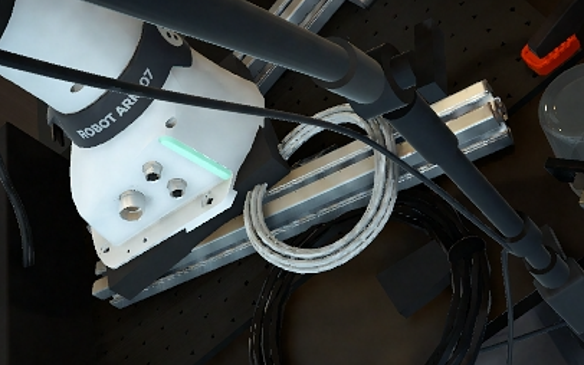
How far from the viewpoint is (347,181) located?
0.63 m

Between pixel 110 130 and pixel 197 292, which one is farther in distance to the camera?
pixel 197 292

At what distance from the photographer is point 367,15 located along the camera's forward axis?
790mm

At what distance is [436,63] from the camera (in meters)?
0.35

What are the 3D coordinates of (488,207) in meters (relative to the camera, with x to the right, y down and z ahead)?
(0.113, 0.015, 0.450)

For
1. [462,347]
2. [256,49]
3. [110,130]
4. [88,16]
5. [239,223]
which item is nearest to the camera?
[256,49]

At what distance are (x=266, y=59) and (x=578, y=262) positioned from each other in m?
0.36

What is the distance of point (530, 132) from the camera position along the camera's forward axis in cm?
60.8

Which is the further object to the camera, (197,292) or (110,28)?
(197,292)

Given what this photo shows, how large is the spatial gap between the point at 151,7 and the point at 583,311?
0.45 metres

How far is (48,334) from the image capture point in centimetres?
74.7

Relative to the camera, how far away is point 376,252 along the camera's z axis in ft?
2.11

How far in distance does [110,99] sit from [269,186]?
15.9 centimetres

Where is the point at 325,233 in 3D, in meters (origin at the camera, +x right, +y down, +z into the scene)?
(0.029, 0.044, 0.669)

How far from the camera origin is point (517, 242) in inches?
18.61

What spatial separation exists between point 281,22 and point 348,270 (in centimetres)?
42.8

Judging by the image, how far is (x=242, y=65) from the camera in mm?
785
